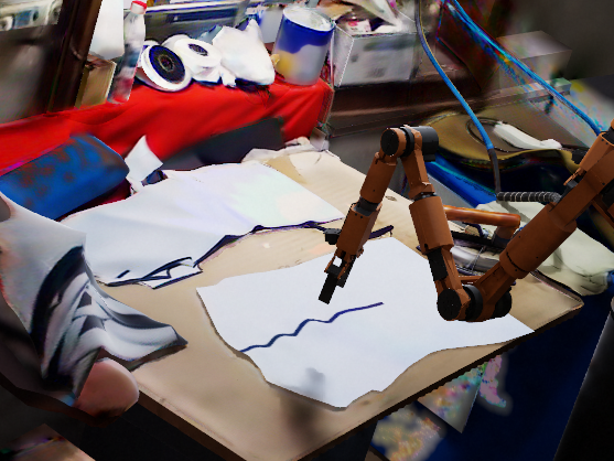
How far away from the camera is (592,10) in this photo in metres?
6.191

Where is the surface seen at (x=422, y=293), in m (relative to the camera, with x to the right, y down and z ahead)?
(0.232, 0.127, 4.925)

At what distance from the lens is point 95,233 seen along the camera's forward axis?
15.533 ft

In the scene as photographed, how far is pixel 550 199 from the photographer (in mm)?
5169

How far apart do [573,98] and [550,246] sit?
187.9 centimetres

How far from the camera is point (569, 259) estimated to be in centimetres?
520.7

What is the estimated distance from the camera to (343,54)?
5.350 metres

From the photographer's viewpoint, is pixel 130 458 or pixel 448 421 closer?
pixel 130 458

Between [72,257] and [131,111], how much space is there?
0.791 m

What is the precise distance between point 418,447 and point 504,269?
59.94 inches

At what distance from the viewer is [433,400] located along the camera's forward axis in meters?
5.670

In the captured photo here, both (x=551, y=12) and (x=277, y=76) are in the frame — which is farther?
(x=551, y=12)

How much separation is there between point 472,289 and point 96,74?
1005mm

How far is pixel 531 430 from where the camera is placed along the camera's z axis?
5.497m

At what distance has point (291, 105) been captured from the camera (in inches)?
209.62

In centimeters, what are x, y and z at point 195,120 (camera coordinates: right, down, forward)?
(-23.3, -23.0, 514.7)

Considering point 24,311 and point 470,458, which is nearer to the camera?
point 24,311

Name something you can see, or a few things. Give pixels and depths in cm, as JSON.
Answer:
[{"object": "clear bottle", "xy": [131, 23], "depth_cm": 490.2}, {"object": "long thin hose", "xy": [504, 195], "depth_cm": 530.5}]
